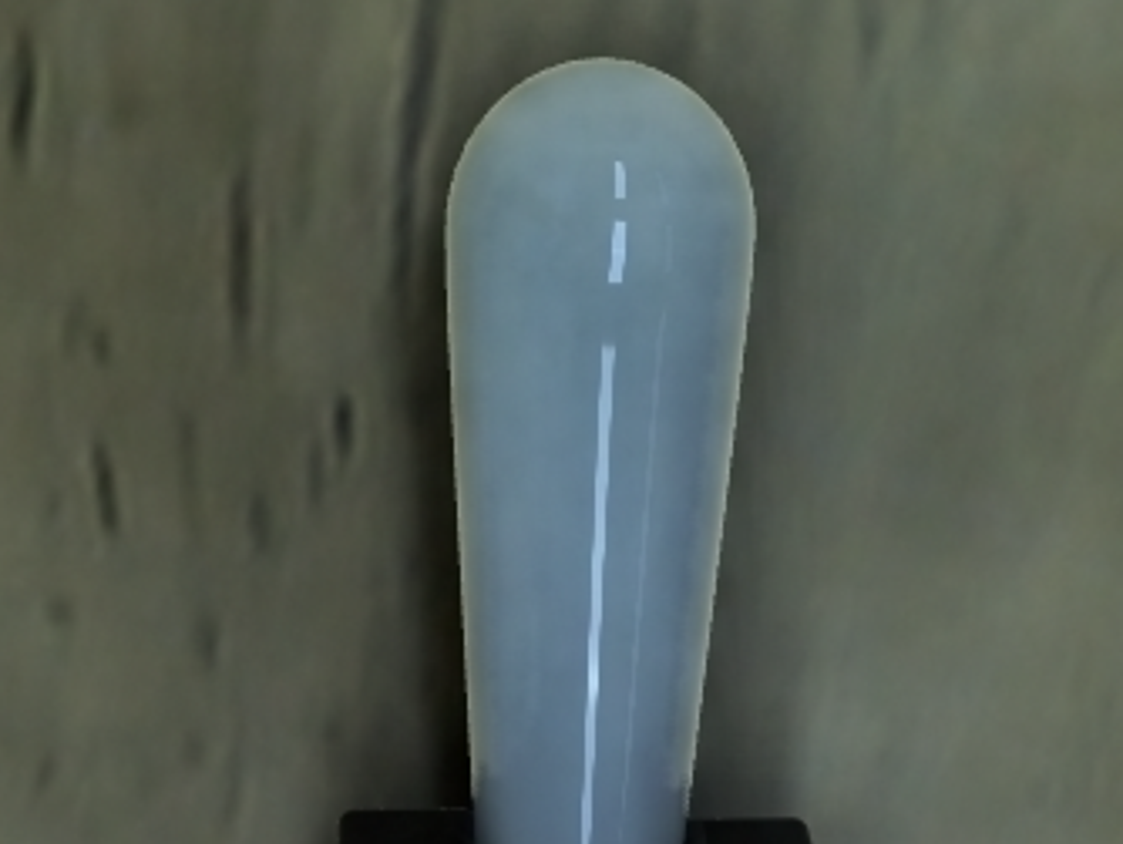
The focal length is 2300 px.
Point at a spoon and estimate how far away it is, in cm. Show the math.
Position in the image: (556, 499)
Edge pixels: (460, 568), (715, 568)
Apparent span = 715 - 460 = 255 px
Actual span ≈ 1.2 cm
Depth = focal length × actual span / apparent span = 2300 × 1.2 / 255 = 10.8 cm
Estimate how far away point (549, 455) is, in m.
0.099
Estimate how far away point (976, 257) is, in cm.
11.2
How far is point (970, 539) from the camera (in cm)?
11.7
